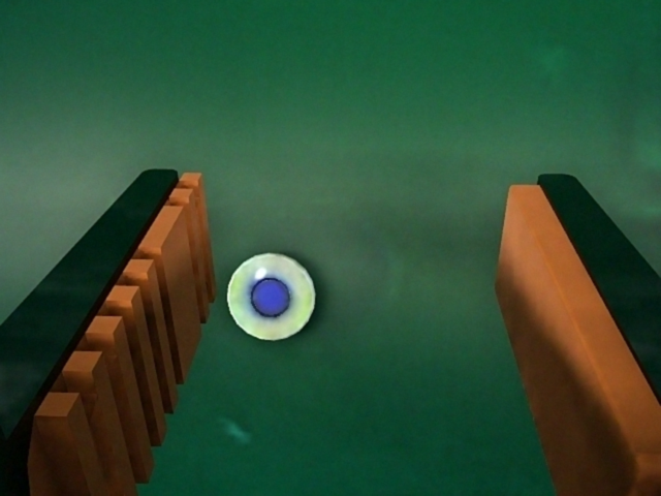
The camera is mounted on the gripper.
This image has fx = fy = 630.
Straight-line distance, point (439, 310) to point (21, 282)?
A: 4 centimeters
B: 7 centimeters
B
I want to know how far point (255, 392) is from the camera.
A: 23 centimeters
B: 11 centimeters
B
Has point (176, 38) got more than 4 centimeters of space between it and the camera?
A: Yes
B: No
A
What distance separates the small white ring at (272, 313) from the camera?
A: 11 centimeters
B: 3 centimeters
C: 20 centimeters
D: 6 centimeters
A
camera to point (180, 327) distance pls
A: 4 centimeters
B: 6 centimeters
B
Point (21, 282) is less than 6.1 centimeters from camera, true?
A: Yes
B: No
B
